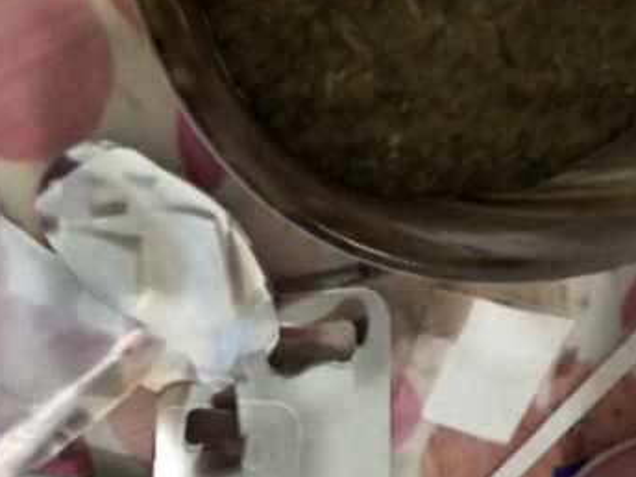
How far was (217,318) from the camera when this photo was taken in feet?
0.493

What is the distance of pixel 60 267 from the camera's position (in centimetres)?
15.2

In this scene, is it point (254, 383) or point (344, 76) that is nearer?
point (344, 76)

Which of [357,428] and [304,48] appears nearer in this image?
[304,48]

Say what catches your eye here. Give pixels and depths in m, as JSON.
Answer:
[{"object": "blank bottle opener", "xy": [315, 459], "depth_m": 0.169}]

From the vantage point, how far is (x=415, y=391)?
6.95 inches

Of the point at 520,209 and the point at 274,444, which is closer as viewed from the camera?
the point at 520,209

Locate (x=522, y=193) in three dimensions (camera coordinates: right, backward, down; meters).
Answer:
(0.028, -0.083, -0.006)

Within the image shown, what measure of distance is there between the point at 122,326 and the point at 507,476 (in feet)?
0.457

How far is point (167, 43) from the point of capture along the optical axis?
0.051 metres

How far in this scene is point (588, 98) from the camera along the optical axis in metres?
0.079

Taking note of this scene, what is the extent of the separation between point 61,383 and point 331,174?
11.2cm

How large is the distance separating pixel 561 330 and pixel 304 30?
13.6 cm

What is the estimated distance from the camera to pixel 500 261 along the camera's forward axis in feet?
0.198

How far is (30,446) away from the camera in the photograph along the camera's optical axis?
0.151m

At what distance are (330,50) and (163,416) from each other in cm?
13.1

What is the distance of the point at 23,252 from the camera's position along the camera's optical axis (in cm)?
14.9

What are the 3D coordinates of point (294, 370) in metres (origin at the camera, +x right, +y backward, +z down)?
(-0.008, -0.162, 0.042)
